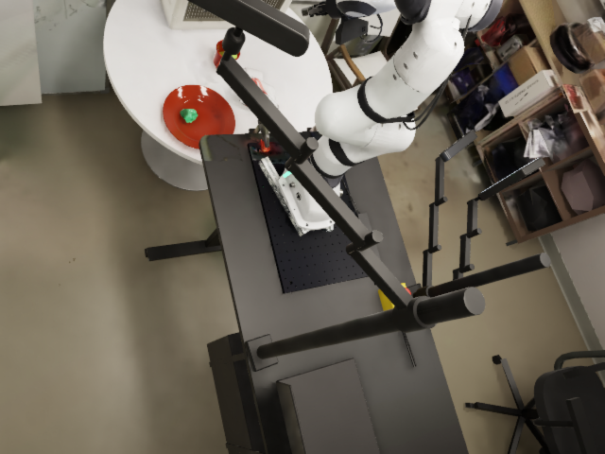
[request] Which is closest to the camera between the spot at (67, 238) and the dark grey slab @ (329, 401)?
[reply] the dark grey slab @ (329, 401)
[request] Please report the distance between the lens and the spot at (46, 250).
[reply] 205 cm
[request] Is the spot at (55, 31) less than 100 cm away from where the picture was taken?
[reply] no
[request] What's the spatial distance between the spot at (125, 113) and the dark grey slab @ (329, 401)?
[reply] 183 cm
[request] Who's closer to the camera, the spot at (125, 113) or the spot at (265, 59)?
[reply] the spot at (265, 59)
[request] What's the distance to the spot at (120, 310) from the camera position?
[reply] 210 cm
